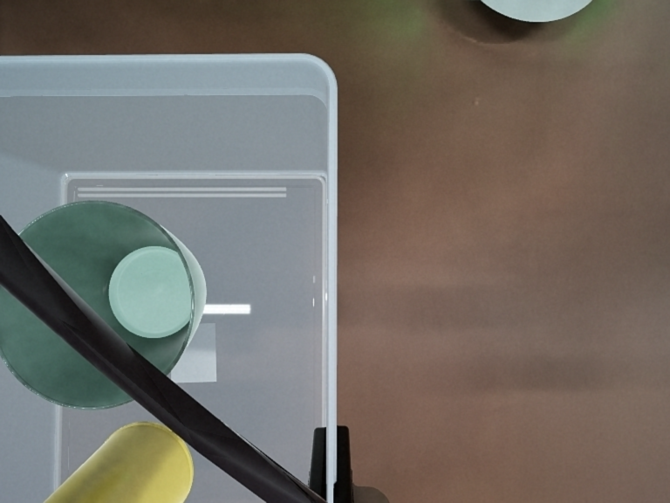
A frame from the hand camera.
How far does the camera sit from the surface at (590, 242)? Round it. Answer: 0.23 m
More than 0.15 m between the camera and the surface at (389, 31)? Reply YES or NO. Answer: YES
what is distance of the surface at (564, 478) to the camera
Round it. Answer: 0.22 m
What's the range from the camera to the surface at (369, 114)? Round it. Answer: 0.23 m
Find the depth of the surface at (540, 158). Round it. Answer: 0.23 m
Guess how far the surface at (440, 90) is from the lens. Round it. Answer: 0.23 m
Report the depth value at the surface at (428, 14). Round it. Answer: 0.23 m
Give me the direct distance from the surface at (389, 31) to the surface at (428, 14). Round it. Answer: 0.04 m
